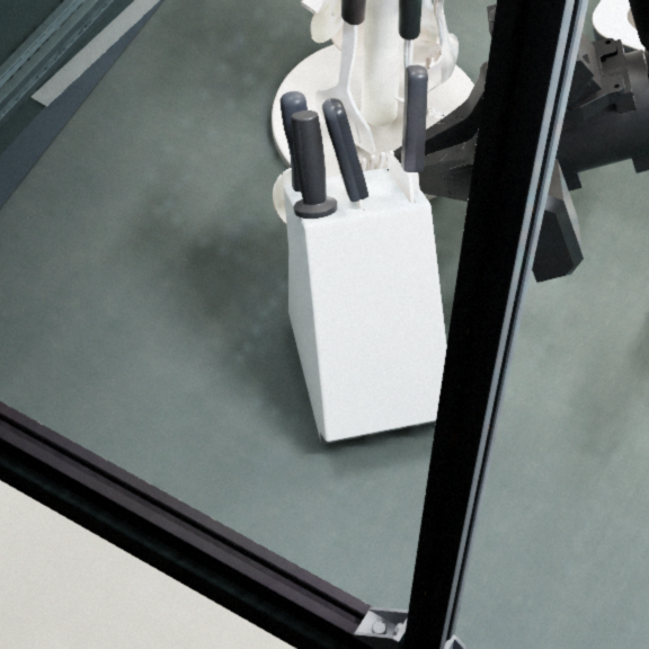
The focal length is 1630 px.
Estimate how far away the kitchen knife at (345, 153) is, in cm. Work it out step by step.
True size ≈ 6.3 cm
Edges: (329, 98), (363, 210)
Size in pixels = √((363 − 329)² + (210 − 98)²) = 117 px
Distance from the camera = focal length × true size ÷ size in pixels = 1630 × 6.3 ÷ 117 = 87.8 cm
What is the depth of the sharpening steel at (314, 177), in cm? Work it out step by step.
True size ≈ 5.7 cm
Edges: (313, 110), (315, 218)
Size in pixels = √((315 − 313)² + (218 − 110)²) = 108 px
Distance from the camera = focal length × true size ÷ size in pixels = 1630 × 5.7 ÷ 108 = 86.0 cm
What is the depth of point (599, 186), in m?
1.045
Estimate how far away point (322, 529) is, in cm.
90.9
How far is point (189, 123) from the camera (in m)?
1.069
